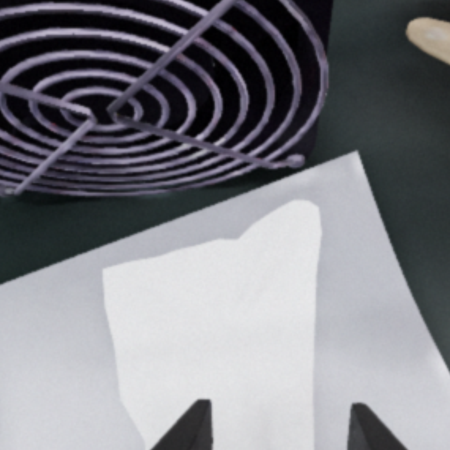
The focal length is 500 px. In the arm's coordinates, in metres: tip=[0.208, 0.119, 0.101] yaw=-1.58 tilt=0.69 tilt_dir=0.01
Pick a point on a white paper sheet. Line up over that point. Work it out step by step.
White paper sheet: pixel (62, 370)
Going straight down, the gripper lands at: (282, 410)
Error right in the image: about -0.075 m
Error up in the image: about 0.011 m
Image right, in the arm's axes = (cos(yaw), sin(yaw)) = (cos(-1.58), sin(-1.58)) = (-0.009, -1.000)
Image up, in the arm's axes = (-sin(yaw), cos(yaw)) = (1.000, -0.009)
Move = error right * image right + error up * image up = -0.075 * (-0.009, -1.000) + 0.011 * (1.000, -0.009) = (0.012, 0.075) m
New position = tip + move = (0.208, 0.119) + (0.012, 0.075) = (0.220, 0.194) m
Distance to move = sqrt(0.012^2 + 0.075^2) = 0.076 m
Lined up already (within 0.02 m)? 0.076 >= 0.02, so no
